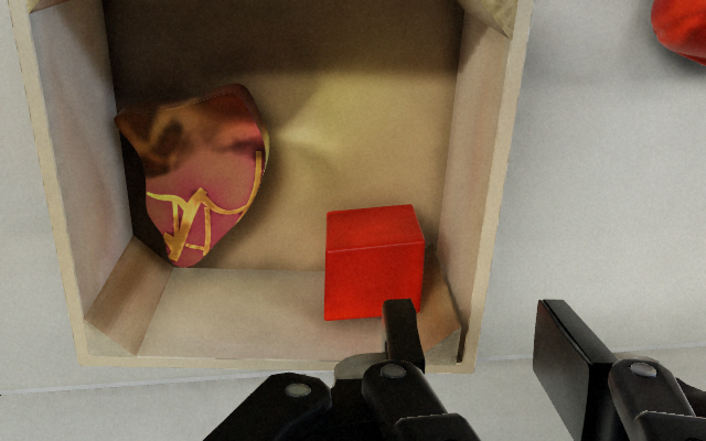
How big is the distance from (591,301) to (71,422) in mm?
235

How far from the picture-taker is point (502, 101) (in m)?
0.171

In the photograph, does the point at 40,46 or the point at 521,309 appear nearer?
the point at 40,46

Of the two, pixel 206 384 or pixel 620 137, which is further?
pixel 206 384

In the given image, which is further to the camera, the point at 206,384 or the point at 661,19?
the point at 206,384

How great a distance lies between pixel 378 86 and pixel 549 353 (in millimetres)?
115

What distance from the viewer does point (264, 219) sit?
250 millimetres

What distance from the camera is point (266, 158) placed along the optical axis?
0.228 meters

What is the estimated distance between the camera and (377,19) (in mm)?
216

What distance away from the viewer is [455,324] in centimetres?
20.7

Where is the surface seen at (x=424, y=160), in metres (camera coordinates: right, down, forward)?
(0.027, -0.023, 0.241)

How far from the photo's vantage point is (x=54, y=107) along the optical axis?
0.174 meters

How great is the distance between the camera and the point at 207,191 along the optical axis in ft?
0.756

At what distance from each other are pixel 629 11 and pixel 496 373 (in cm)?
15.9

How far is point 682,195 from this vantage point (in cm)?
25.6

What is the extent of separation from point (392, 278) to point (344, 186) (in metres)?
0.045

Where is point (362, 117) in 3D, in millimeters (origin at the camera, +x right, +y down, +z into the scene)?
(3, -38, 232)

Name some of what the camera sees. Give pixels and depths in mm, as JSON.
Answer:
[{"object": "red block", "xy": [370, 268], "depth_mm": 218}]
